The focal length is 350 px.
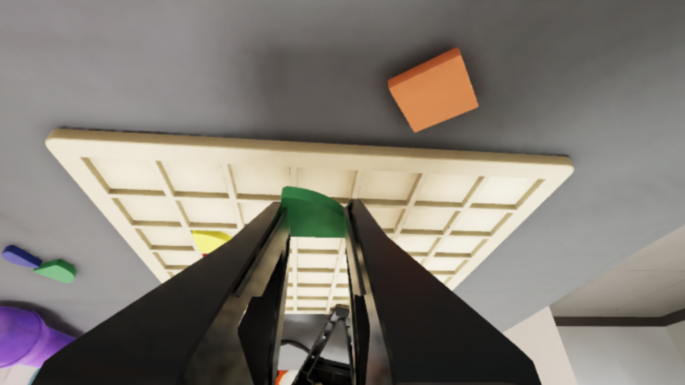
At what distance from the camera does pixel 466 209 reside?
185 mm

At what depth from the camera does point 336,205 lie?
118 millimetres

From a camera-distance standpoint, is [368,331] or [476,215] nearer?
[368,331]

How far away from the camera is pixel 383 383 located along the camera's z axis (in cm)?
5.6

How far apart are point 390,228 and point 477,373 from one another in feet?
0.516

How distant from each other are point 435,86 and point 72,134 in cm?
14.0

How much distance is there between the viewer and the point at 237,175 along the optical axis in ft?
0.531

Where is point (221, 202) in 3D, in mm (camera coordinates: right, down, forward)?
(-62, 5, 179)

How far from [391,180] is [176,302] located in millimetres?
120

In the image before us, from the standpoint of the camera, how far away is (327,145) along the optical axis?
148 millimetres

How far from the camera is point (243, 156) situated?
0.146 metres

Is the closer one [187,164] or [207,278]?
[207,278]

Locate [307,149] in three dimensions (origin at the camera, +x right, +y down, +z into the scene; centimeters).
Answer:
(-1.5, -1.8, 14.6)

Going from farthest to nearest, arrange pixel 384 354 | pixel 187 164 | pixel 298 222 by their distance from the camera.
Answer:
pixel 187 164 > pixel 298 222 > pixel 384 354

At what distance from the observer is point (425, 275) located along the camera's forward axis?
0.233ft

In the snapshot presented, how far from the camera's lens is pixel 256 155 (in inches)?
5.74
